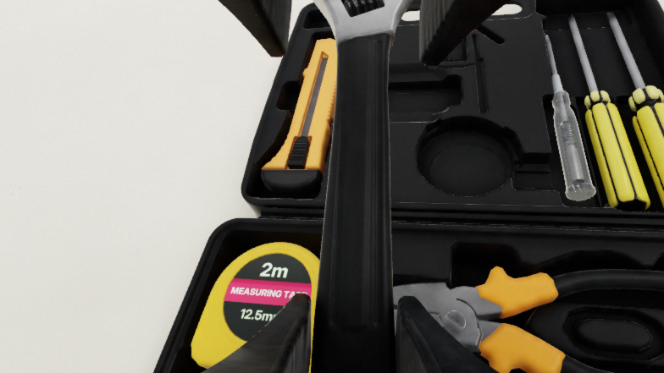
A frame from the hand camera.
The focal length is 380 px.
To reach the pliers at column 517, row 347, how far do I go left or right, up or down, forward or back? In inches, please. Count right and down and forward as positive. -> 2.6, 1.2, 1.0
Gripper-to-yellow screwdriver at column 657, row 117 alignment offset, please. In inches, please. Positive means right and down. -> 6.9, -2.2
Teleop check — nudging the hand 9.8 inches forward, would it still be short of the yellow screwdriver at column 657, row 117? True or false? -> False.
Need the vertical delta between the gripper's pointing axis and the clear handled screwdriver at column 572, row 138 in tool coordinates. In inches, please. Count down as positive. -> -1.8
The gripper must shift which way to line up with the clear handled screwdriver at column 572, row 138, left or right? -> right
